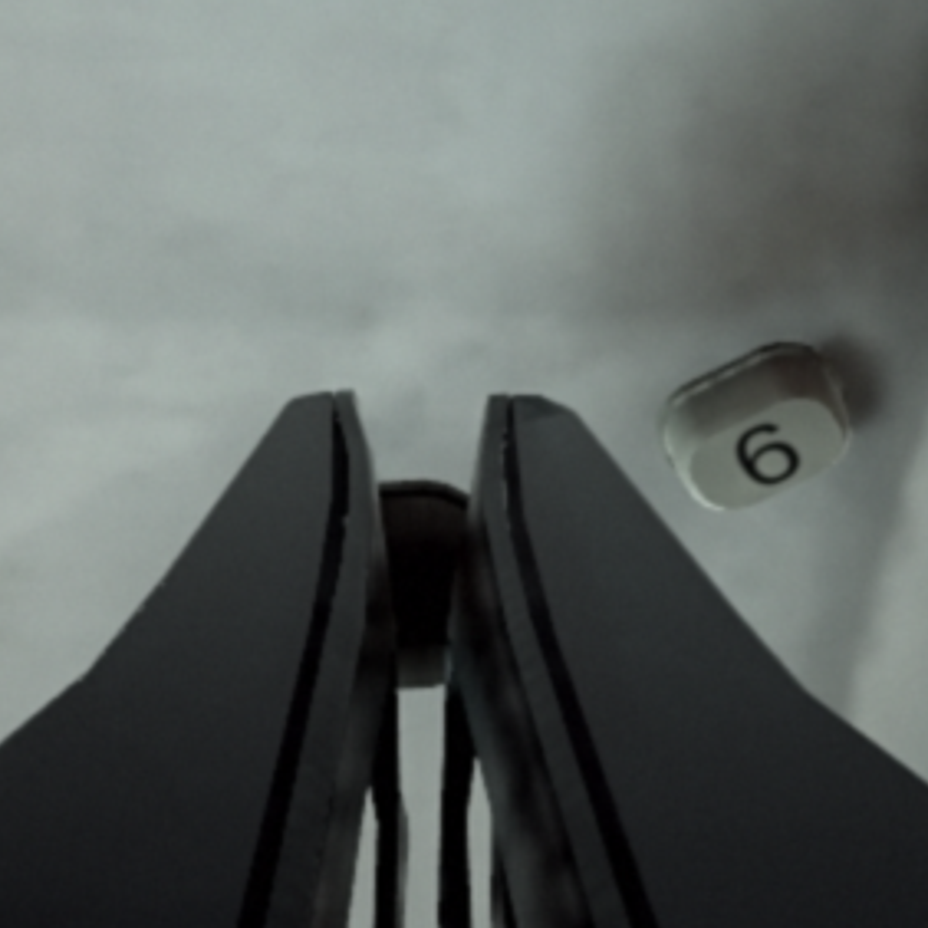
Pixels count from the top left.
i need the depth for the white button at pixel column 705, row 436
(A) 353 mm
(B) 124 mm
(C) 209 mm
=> B
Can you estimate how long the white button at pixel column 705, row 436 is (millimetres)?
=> 12 mm.
